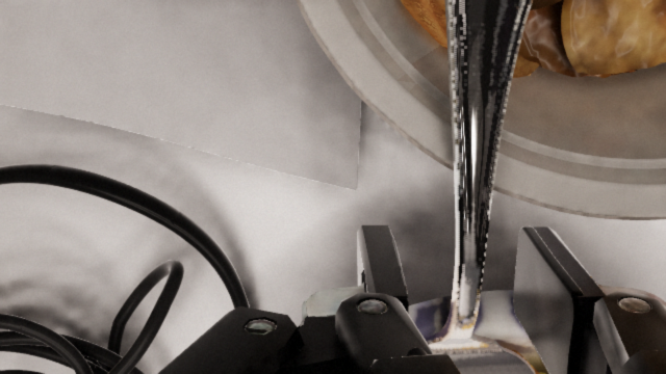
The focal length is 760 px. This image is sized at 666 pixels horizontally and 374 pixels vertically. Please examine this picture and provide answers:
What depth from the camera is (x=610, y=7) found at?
18.3cm

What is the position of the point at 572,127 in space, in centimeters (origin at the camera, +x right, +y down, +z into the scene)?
(5.4, -1.3, 17.0)

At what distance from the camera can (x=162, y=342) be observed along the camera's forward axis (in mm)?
229

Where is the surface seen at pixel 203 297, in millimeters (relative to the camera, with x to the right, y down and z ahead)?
(-39, 33, 225)

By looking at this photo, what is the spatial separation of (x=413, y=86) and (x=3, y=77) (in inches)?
4.74

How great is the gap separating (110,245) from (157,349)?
3.5 centimetres

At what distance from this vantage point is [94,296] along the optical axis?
0.23 m

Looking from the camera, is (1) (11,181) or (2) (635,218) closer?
(2) (635,218)

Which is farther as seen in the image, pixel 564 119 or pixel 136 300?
pixel 136 300

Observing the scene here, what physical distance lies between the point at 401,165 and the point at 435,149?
0.06 meters

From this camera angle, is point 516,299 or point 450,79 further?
point 516,299

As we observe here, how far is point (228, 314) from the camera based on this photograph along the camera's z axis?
123 mm

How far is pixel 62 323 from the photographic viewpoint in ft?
0.76

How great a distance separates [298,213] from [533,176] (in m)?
0.08

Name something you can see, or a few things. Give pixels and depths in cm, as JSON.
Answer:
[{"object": "silver metal utensil", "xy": [480, 117], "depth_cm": 14.4}, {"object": "coiled black cable", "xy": [61, 348], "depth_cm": 19.8}]

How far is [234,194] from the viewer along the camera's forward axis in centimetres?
22.0

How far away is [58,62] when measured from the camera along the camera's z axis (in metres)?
0.21

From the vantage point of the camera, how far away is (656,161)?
6.13 inches
